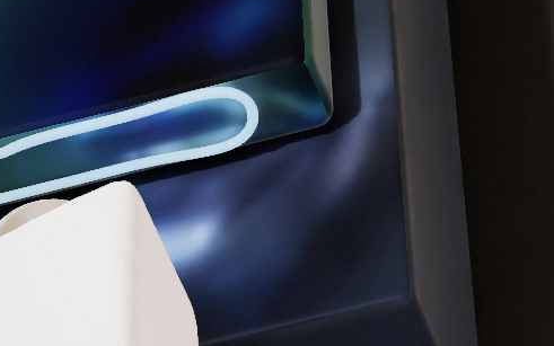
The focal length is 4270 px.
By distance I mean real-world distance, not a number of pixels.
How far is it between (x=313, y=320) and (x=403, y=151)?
0.235 ft

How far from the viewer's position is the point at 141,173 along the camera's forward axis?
52.83 inches

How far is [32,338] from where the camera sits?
2.805 ft

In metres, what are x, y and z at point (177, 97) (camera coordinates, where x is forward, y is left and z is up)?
(1.313, 0.030, 0.023)

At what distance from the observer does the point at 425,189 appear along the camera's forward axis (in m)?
1.339

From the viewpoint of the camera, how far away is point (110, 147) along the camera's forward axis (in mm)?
1328

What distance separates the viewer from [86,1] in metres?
1.359

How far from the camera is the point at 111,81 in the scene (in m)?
1.327

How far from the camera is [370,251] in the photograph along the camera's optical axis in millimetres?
1285

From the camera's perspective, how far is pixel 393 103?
1330 millimetres

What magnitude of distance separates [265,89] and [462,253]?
0.345 feet

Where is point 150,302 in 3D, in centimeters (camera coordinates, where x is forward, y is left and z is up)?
(87.4, 2.6, -2.7)

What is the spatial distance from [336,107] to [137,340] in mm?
484

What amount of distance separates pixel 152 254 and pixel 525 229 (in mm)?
557

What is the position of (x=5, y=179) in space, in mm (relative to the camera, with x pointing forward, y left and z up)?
(1336, 85, -2)

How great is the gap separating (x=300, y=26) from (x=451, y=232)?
0.311 feet

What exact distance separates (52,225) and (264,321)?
40.3cm

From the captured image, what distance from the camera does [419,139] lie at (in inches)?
53.17
